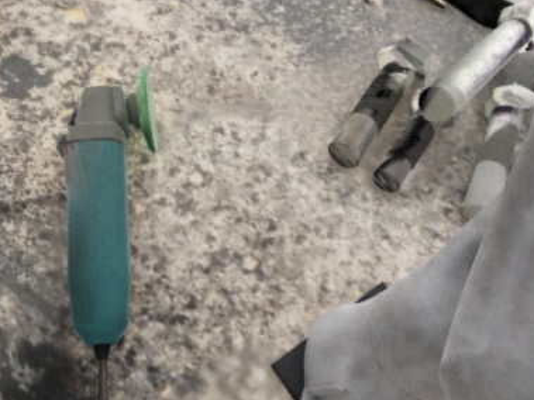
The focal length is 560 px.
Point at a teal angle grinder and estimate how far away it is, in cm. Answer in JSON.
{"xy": [103, 276], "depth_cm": 54.4}
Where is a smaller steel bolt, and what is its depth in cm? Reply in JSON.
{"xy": [354, 135], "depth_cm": 71.3}
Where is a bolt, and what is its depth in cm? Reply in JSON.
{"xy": [395, 161], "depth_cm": 72.4}
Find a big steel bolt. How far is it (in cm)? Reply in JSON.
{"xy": [529, 33], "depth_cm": 84.3}
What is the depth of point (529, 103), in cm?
79.1
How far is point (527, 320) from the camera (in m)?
0.257
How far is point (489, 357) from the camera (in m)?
0.265
